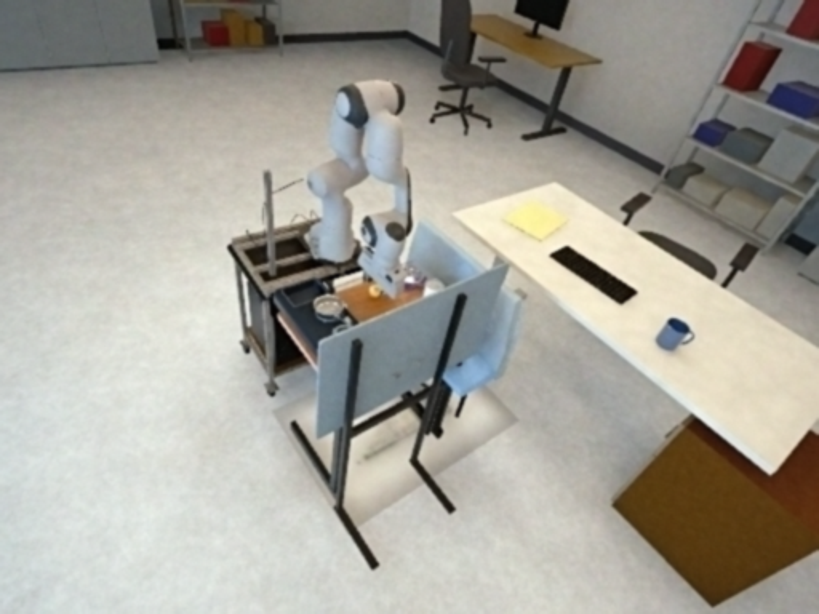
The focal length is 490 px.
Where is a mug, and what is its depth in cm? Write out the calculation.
Pixel: (672, 331)
Edge pixels: (661, 348), (686, 323)
Apparent size = √((686 − 661)² + (348 − 323)²) = 35 px
Real size ≈ 12.2 cm
Distance = focal length × real size ÷ apparent size = 490 × 12.2 ÷ 35 = 170.8 cm
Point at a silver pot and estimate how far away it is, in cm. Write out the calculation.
Pixel: (325, 309)
Edge pixels: (313, 307), (343, 307)
Apparent size = 343 − 313 = 30 px
Real size ≈ 10.0 cm
Distance = focal length × real size ÷ apparent size = 490 × 10.0 ÷ 30 = 163.3 cm
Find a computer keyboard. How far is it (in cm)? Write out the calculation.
Pixel: (595, 272)
Edge pixels: (558, 250), (630, 298)
Apparent size = √((630 − 558)² + (298 − 250)²) = 87 px
Real size ≈ 35.0 cm
Distance = focal length × real size ÷ apparent size = 490 × 35.0 ÷ 87 = 197.1 cm
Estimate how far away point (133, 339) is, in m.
2.332
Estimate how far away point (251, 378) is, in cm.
227.2
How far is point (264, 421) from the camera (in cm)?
211.7
